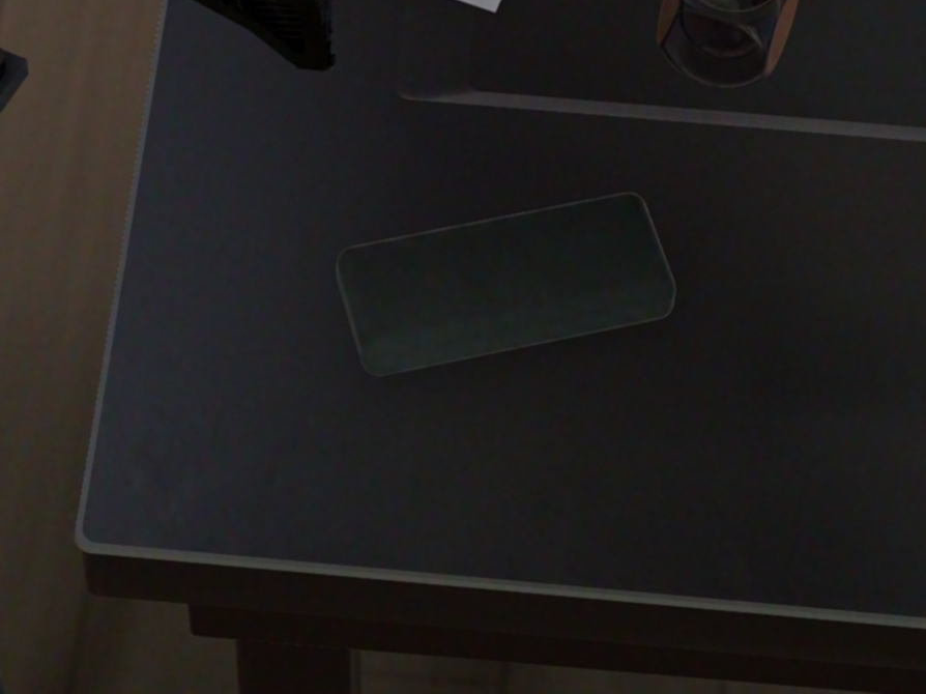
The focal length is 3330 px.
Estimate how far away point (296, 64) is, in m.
1.430
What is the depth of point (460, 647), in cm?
166.5
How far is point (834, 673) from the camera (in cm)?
165.8
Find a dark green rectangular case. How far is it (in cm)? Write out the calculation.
Position in the image: (461, 305)
Endpoints: (347, 315), (662, 251)
Span in the image = sqrt((662 - 347)^2 + (315 - 251)^2) = 321 px
True span: about 15.6 cm
Distance = focal length * true span / span in the image = 3330 * 15.6 / 321 = 161.8 cm
